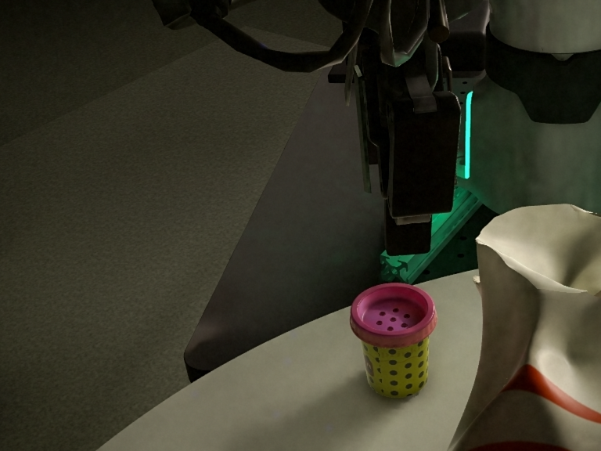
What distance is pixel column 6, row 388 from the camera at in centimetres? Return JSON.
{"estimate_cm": 220.7}

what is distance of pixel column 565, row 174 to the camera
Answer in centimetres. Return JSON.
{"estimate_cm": 69.9}

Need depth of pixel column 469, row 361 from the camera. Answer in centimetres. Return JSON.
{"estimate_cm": 57.3}

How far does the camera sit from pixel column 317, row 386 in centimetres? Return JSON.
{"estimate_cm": 56.9}

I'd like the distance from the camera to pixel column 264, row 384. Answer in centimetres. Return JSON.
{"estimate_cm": 57.6}

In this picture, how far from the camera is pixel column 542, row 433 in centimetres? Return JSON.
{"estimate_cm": 33.2}

